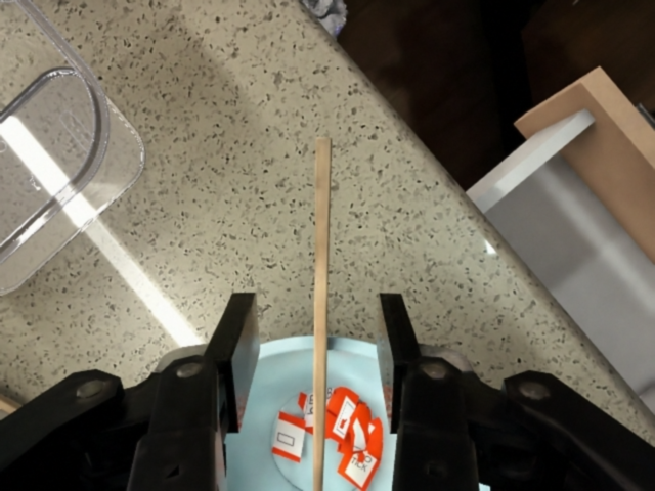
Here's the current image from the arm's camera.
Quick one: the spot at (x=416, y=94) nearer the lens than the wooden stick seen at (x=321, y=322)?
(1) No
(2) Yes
1
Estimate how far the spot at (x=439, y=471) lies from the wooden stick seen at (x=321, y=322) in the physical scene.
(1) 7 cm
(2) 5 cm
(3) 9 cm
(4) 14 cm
4
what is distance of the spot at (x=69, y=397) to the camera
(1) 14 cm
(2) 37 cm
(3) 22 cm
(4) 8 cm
4
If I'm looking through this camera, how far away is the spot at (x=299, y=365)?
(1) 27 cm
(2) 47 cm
1
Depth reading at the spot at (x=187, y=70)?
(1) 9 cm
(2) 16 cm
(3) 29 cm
3
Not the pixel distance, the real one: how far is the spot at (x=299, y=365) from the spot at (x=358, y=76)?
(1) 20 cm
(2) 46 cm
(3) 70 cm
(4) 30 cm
1
